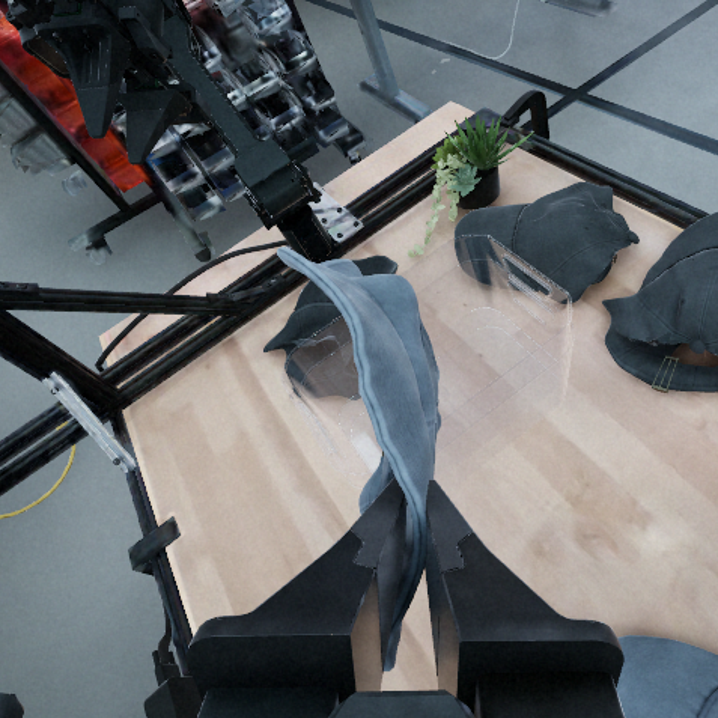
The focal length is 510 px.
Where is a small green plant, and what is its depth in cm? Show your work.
Location: (468, 190)
Edges: (435, 174), (490, 204)
Span in pixels = √((490 - 435)² + (204 - 174)²) = 63 px
Physical span ≈ 9.2 cm
Distance from the camera = focal length × physical span / span in pixels = 510 × 9.2 / 63 = 74.5 cm
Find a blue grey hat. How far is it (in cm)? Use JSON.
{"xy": [387, 312], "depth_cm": 22.6}
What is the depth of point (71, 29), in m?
0.37
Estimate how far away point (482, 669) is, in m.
0.09
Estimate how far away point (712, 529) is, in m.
0.44
